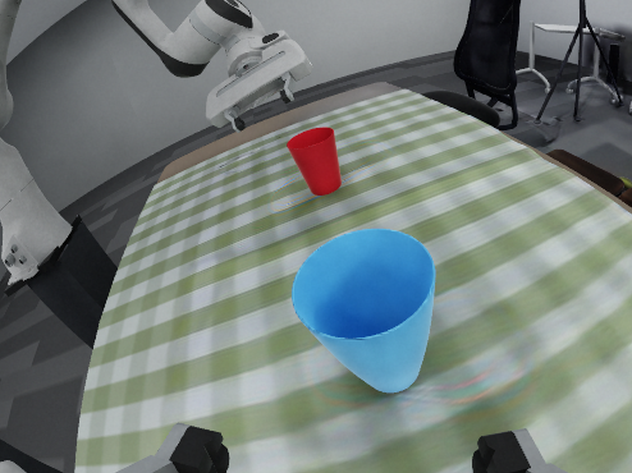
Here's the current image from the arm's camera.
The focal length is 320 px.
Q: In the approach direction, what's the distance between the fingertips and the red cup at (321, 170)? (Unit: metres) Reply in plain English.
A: 0.359m from the fingertips.
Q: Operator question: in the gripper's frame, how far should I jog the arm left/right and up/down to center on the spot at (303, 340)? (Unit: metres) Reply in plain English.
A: Shift 0.048m left and 0.072m down.
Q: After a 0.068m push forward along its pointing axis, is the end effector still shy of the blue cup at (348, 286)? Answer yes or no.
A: Yes.
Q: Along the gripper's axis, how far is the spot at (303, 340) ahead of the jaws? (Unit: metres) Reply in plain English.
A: 0.178m more.
